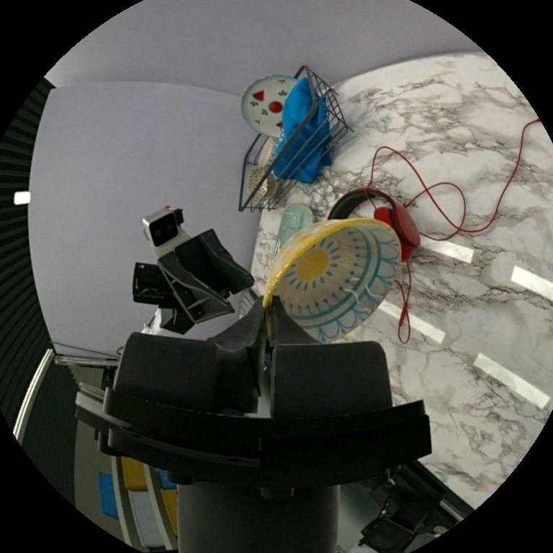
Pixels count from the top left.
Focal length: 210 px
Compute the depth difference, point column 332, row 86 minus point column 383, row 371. 0.365 m farther.
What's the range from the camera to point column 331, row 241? It's roughly 0.172 m from the lens.
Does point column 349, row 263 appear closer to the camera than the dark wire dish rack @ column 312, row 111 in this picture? yes
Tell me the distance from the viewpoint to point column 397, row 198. I'd estimate 0.299 m.
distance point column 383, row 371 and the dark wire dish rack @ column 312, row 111 Somewhere around 0.383 m.
